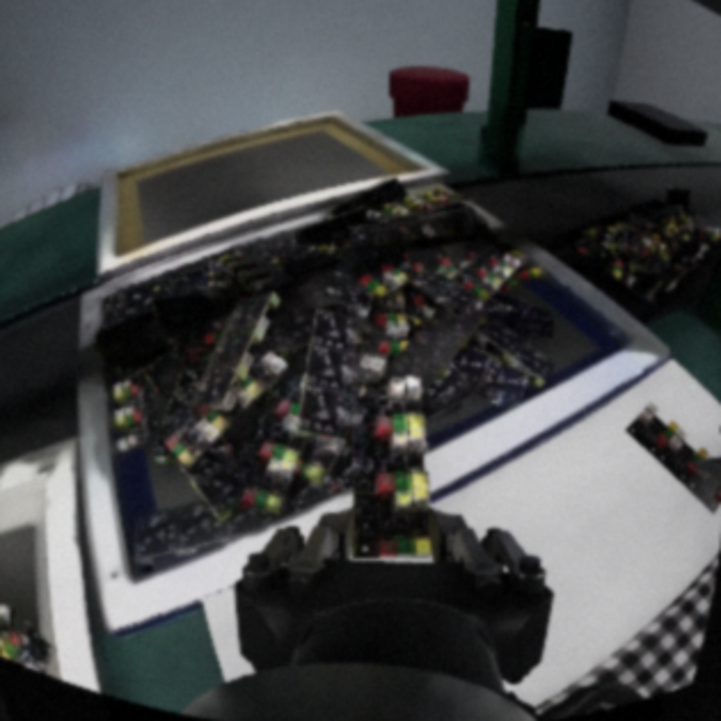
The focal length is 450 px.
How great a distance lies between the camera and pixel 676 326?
0.425 meters

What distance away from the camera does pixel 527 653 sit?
10.1cm

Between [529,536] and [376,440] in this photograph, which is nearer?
[376,440]

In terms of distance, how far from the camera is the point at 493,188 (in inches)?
26.29

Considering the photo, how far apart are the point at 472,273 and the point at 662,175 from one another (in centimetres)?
72.8

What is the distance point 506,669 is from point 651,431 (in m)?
0.306

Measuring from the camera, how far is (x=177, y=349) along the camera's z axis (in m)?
0.388

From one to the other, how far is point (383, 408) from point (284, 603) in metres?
0.162

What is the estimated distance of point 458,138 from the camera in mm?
820

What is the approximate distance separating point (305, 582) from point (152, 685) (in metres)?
0.209

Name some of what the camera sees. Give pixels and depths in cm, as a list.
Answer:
- shallow rectangular tray (202, 195): 65.8 cm
- white tray (14, 490): 29.4 cm
- circuit board strip (383, 458): 24.2 cm

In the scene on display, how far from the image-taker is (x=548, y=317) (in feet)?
1.368

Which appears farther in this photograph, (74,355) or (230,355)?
(74,355)

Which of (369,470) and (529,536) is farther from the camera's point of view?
(529,536)

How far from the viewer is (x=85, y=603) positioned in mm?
231

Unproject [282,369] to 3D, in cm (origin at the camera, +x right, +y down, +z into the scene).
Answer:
(-5.8, 0.7, 33.6)

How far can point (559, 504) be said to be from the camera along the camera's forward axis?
0.938ft

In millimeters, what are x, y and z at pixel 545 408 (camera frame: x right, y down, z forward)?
(144, 37, 331)
